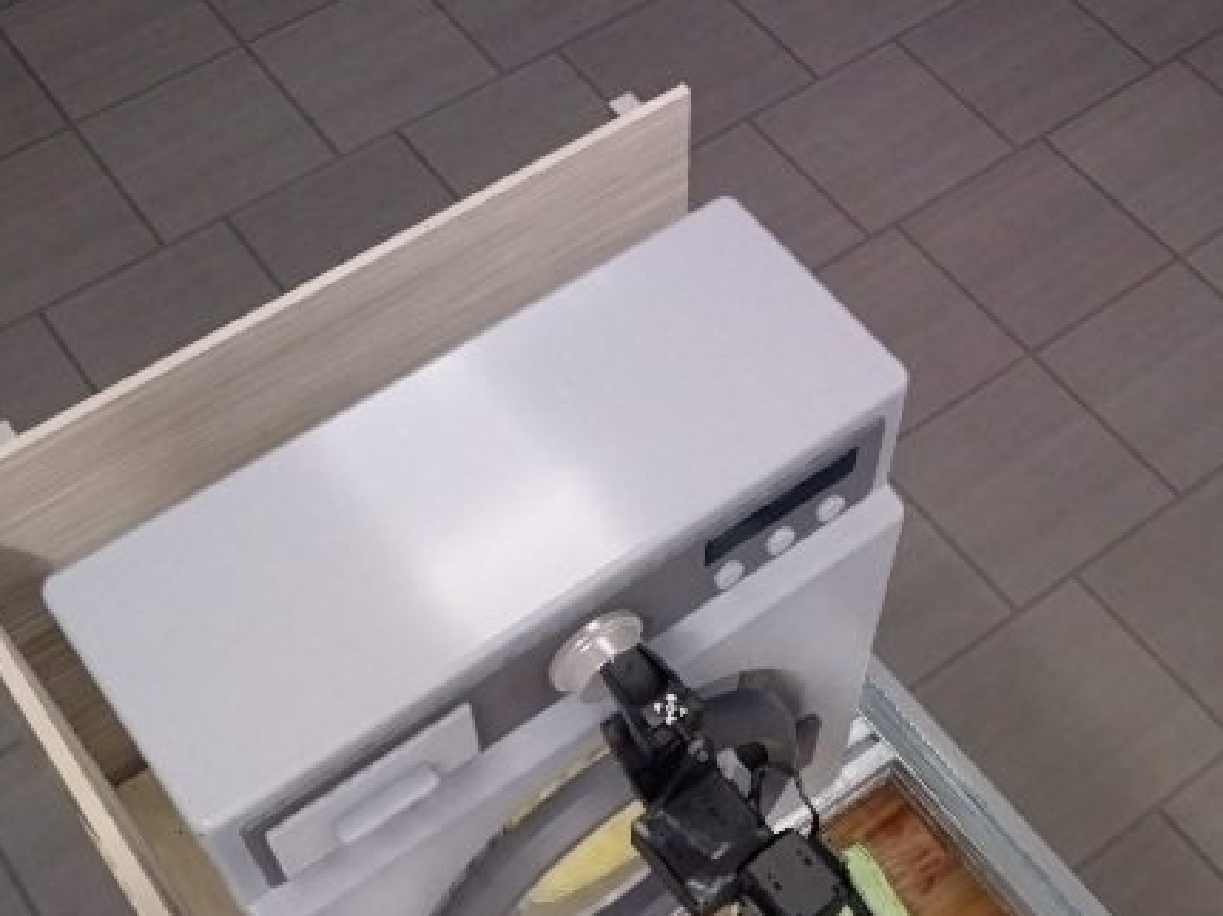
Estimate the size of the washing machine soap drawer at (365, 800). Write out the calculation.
Actual span ≈ 10.1 cm
Endpoints: (276, 858), (474, 730)
Span in pixels = √((474 − 276)² + (858 − 730)²) = 236 px
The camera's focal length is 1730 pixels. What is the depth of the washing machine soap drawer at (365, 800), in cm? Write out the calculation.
Distance from the camera = focal length × actual span ÷ span in pixels = 1730 × 10.1 ÷ 236 = 74.0 cm
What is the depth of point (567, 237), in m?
1.205
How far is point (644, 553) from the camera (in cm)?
76.4
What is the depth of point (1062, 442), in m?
2.431
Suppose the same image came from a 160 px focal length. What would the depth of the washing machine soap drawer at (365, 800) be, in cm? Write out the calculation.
Distance from the camera = focal length × actual span ÷ span in pixels = 160 × 10.1 ÷ 236 = 6.8 cm
